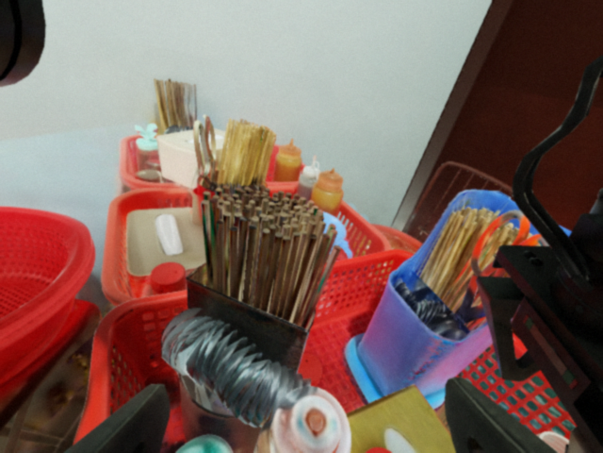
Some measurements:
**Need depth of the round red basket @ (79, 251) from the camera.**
The round red basket @ (79, 251) has a depth from the camera of 53.4 cm.

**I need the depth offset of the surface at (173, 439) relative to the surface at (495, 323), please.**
The depth of the surface at (173, 439) exceeds that of the surface at (495, 323) by 12.7 cm.

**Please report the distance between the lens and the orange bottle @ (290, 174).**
From the lens, the orange bottle @ (290, 174) is about 70.0 cm away.

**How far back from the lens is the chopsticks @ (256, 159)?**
The camera sees the chopsticks @ (256, 159) at a depth of 50.8 cm.

